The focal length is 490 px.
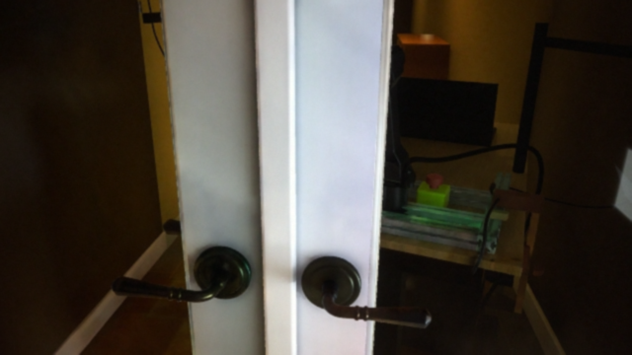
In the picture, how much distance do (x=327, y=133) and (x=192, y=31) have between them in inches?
6.53

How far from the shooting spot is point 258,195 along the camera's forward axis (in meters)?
0.53

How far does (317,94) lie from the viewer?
1.591 ft

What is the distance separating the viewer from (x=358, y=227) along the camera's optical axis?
1.736 ft

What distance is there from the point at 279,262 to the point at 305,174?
10.6 centimetres

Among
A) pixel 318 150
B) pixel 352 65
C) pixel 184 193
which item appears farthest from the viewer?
pixel 184 193

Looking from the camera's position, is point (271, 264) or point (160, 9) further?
point (271, 264)

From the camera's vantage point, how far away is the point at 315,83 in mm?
481

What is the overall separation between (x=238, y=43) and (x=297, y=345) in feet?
1.17

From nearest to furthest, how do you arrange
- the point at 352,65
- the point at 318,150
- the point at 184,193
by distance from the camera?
1. the point at 352,65
2. the point at 318,150
3. the point at 184,193

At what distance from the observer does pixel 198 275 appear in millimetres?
568

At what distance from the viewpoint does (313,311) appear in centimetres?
57.3

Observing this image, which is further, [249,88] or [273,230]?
[273,230]

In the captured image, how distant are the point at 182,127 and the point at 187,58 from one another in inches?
2.83

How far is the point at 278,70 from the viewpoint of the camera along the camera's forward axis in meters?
0.47

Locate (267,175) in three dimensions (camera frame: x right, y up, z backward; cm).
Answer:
(-5.1, 0.3, -50.9)

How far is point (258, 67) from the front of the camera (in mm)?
472

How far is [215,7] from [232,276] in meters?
0.29

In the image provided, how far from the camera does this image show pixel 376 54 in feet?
1.53

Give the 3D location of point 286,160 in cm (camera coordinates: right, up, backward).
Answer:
(-3.0, 1.8, -50.1)

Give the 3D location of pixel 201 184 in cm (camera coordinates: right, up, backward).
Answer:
(-12.4, -0.8, -53.4)

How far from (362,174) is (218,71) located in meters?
0.18

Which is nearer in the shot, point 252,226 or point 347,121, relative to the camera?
point 347,121
